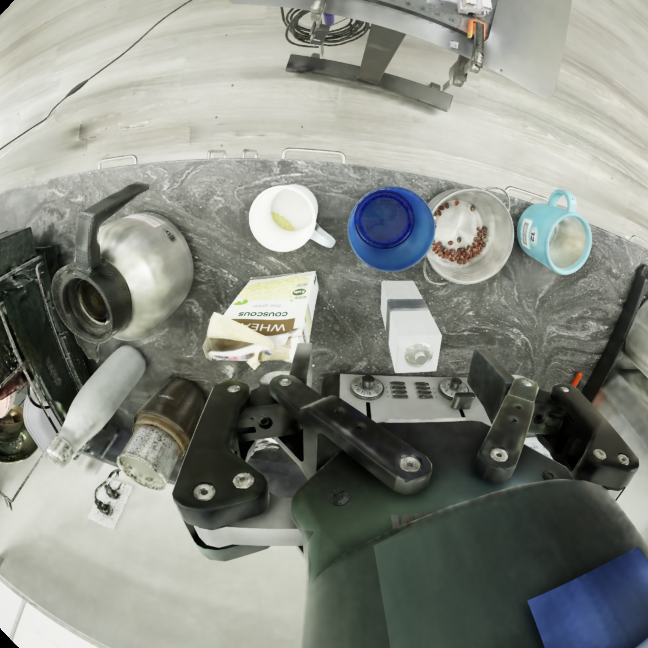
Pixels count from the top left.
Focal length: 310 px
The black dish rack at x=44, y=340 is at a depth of 40.7 cm.
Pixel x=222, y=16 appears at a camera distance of 78.8 cm.
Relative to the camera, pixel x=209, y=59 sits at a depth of 89.3 cm.
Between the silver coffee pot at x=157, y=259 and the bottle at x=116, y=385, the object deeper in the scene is the bottle.
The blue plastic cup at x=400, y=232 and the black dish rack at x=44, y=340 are 60.9 cm apart.
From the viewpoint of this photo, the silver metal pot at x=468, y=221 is 37.7 cm away.
